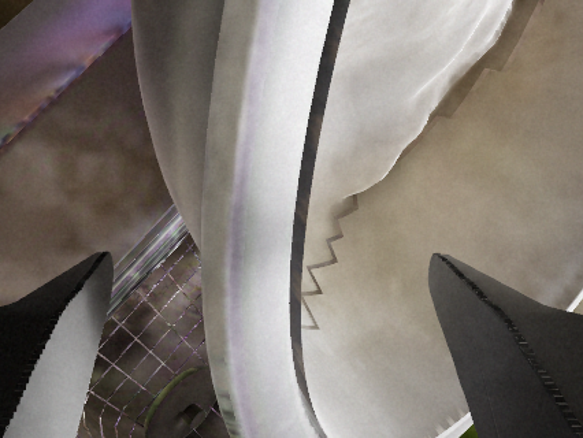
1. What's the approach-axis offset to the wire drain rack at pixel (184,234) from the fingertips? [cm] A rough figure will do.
16 cm
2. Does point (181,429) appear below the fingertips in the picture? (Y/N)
Y
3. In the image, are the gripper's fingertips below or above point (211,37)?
Below
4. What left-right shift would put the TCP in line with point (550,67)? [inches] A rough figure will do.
6 in to the right
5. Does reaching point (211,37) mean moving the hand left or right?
Left
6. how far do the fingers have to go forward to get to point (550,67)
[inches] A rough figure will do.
10 in
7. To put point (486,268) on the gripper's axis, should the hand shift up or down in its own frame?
Down
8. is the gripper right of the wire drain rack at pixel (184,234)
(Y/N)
Y
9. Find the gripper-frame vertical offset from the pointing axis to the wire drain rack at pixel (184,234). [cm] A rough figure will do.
7 cm down
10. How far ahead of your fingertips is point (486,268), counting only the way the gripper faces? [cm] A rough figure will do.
19 cm
